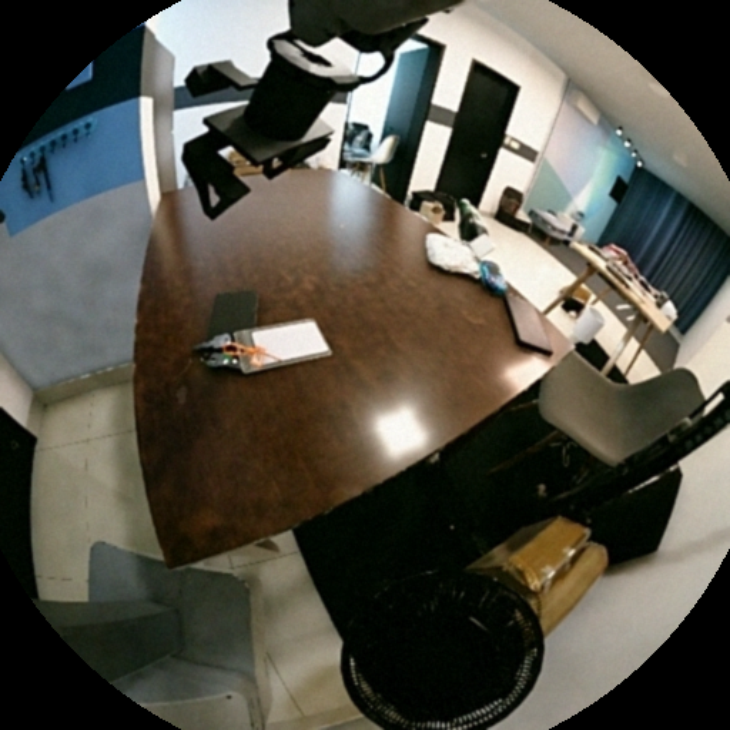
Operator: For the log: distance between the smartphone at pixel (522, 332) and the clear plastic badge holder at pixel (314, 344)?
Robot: 34.2 centimeters
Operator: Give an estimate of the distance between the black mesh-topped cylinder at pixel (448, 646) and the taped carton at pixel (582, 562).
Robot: 64.4 centimeters
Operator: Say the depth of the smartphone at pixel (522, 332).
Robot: 42.5 centimeters
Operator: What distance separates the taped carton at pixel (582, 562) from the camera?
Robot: 50.9 centimeters
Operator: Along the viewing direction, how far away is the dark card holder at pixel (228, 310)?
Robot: 35.1 centimeters
